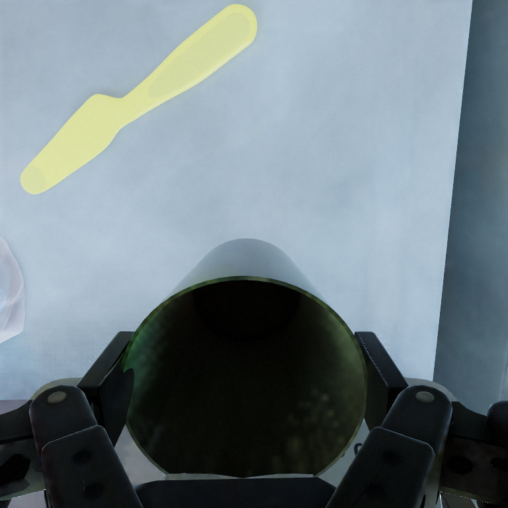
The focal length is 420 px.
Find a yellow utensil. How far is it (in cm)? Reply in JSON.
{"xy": [189, 69], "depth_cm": 23.6}
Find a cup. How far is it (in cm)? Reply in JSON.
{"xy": [279, 357], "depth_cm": 20.3}
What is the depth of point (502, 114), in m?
0.314
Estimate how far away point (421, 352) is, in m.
0.284
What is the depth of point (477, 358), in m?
0.357
